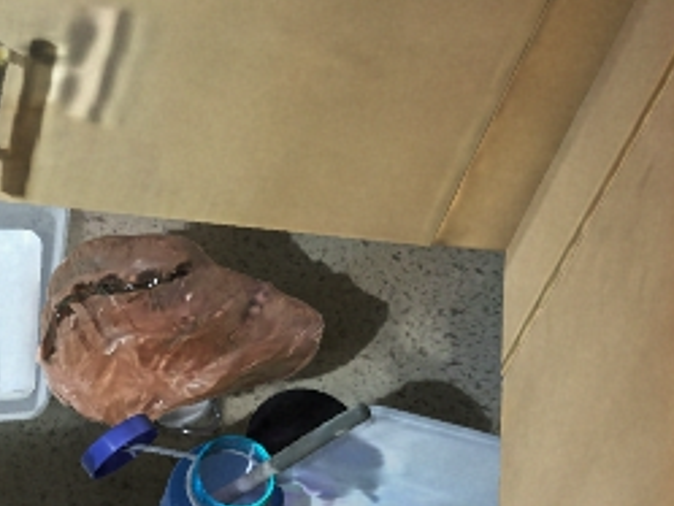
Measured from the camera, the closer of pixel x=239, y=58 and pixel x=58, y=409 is pixel x=239, y=58.
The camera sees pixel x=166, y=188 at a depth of 8.1 ft.
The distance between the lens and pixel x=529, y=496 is 7.8 ft.
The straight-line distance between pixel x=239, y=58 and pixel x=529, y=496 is 1.1 ft.
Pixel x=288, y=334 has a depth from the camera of 10.0 ft.
